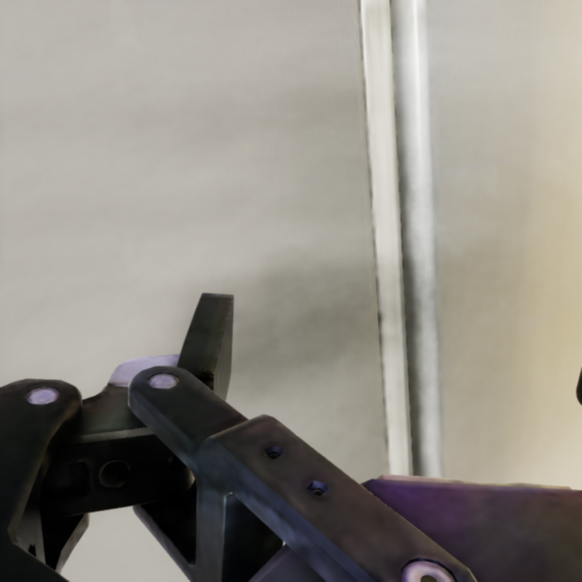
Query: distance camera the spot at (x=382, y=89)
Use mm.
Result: 255
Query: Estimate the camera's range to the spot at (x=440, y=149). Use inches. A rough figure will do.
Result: 11
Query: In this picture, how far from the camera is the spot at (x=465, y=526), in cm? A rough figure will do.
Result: 9
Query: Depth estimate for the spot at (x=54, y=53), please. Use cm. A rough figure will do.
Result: 16
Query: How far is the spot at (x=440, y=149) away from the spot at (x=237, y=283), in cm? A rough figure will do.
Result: 12
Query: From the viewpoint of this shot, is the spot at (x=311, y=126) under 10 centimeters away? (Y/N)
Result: N.
